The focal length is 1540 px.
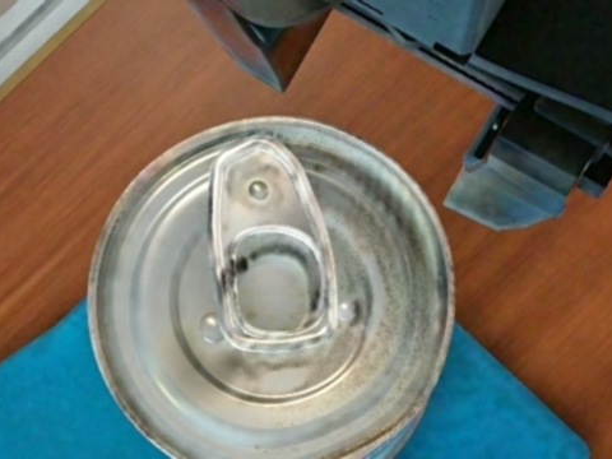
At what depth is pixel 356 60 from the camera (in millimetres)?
383

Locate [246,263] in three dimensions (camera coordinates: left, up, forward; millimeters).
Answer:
(11, -6, 286)

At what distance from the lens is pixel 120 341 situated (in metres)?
0.283

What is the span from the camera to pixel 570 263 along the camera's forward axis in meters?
0.369

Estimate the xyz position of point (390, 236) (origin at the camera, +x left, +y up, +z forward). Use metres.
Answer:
(-0.016, -0.001, 0.285)

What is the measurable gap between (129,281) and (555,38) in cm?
10.5

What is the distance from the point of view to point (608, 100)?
21.1 cm

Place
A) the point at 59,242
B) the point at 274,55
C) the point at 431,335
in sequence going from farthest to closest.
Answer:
the point at 59,242
the point at 431,335
the point at 274,55

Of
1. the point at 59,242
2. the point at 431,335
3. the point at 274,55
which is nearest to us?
the point at 274,55

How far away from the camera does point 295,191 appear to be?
28.7cm

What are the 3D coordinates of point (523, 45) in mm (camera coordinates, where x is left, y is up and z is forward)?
(-30, 26, 213)

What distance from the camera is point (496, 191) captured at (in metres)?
0.248

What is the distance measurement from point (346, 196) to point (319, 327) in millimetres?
25

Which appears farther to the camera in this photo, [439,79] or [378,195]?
[439,79]

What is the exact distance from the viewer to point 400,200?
0.287m

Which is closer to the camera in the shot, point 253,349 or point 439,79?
point 253,349

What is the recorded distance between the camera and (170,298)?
284mm

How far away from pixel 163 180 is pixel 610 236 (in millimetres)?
129

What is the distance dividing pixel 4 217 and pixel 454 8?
0.205 meters

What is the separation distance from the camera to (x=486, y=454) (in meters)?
0.354

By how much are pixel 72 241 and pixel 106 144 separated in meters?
0.026

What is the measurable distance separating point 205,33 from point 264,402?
13.4 centimetres
